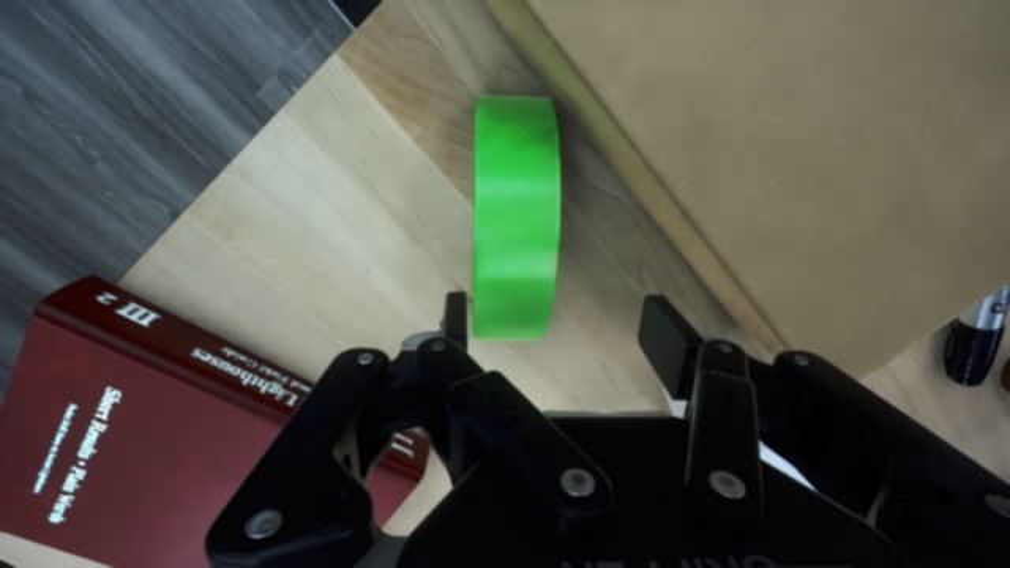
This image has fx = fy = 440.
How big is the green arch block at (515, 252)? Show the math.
Physical size ≈ 12.9 cm
Edge pixels: (514, 340), (518, 96)
Size in pixels = √((518 − 514)² + (340 − 96)²) = 244 px
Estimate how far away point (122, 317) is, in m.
0.258
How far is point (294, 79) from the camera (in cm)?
101.3
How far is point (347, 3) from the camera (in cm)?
96.1
